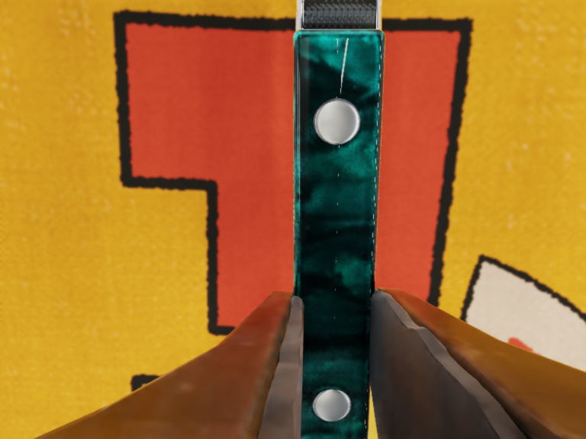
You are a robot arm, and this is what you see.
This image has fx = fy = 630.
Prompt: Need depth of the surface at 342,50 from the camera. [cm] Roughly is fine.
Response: 9 centimetres

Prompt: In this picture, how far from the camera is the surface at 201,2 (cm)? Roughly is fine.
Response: 13 centimetres

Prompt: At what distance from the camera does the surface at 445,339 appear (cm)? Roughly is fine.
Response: 6 centimetres

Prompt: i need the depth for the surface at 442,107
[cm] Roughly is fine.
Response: 13 centimetres

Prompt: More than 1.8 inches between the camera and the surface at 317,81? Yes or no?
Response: yes

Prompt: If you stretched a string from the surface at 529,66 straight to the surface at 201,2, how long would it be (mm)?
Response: 69 millimetres

